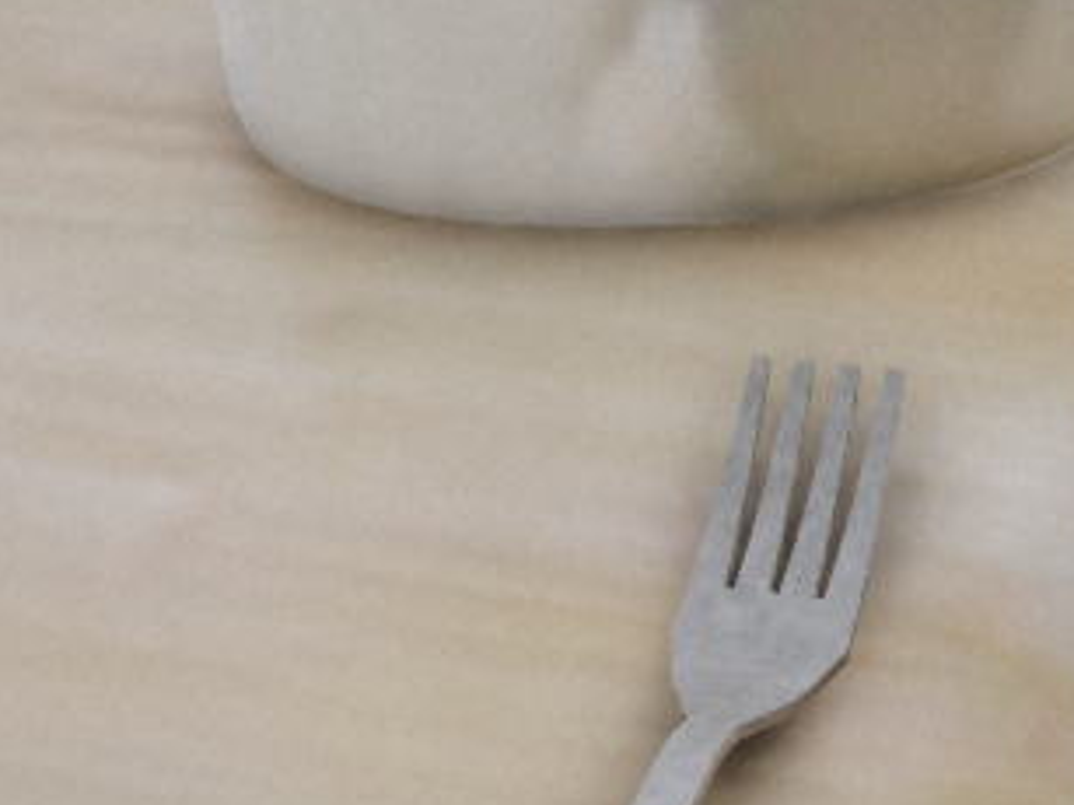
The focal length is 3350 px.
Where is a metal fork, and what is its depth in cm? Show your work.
Position in the image: (718, 691)
Edges: (671, 631), (832, 679)
Size in the image = √((832 − 671)² + (679 − 631)²) = 168 px
True size ≈ 2.4 cm
Distance = focal length × true size ÷ size in the image = 3350 × 2.4 ÷ 168 = 47.9 cm
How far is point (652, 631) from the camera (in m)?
0.457
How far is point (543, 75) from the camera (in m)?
0.514
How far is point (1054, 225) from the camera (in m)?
0.516
